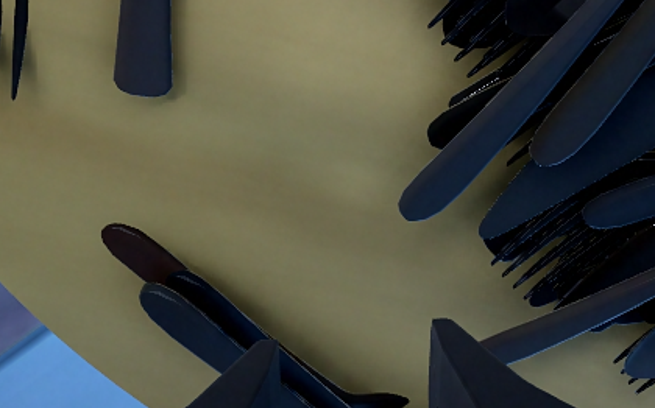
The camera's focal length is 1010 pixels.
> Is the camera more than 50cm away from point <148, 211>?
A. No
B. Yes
A
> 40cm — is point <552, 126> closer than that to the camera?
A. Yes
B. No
A
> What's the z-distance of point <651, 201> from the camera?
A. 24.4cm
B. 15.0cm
A
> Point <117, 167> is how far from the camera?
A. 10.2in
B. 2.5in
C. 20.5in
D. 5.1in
A
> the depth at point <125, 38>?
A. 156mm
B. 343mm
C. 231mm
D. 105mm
C
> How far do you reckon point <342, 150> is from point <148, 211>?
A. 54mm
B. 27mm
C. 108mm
A
